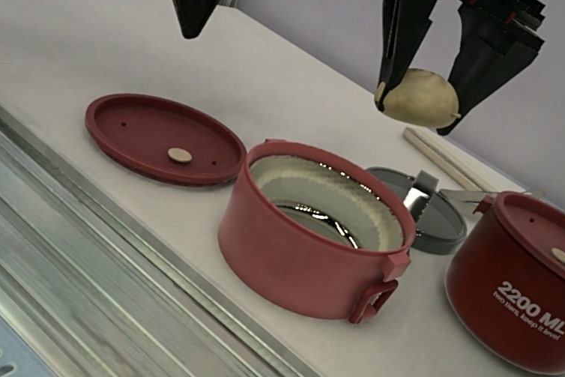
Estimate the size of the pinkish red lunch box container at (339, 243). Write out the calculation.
Actual span ≈ 13.7 cm
Edge pixels: (229, 198), (404, 271)
Apparent span = √((404 − 229)² + (271 − 198)²) = 190 px
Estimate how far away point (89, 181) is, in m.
0.35
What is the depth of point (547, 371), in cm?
38.0
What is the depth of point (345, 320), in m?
0.35
